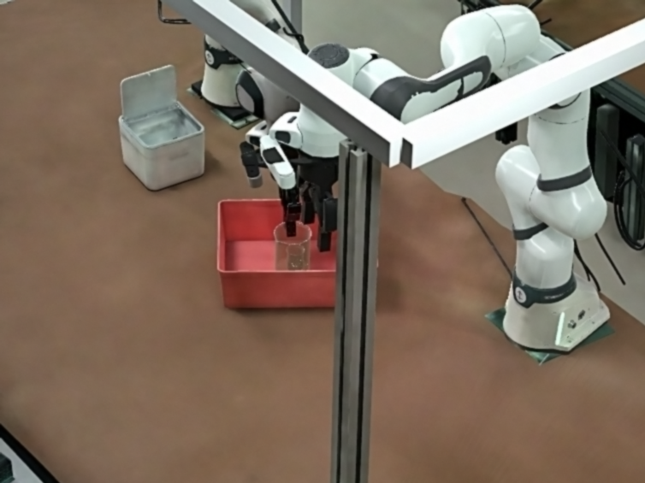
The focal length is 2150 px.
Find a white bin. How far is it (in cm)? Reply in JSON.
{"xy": [153, 106], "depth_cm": 467.0}
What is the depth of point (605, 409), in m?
4.16
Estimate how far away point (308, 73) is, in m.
2.79
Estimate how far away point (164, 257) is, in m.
4.47
